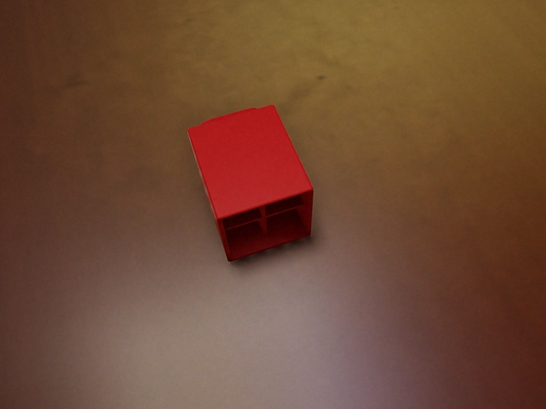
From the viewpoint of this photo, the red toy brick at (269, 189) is 15.4 cm away.
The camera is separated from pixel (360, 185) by 19.1 cm.
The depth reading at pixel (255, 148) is 16.2 cm.
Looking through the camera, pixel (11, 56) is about 23.6 cm away.
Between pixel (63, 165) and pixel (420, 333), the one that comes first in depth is pixel (420, 333).
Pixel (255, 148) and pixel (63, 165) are 8.8 cm apart.
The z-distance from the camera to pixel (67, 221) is 18.7 cm.
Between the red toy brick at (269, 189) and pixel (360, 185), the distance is 5.1 cm.
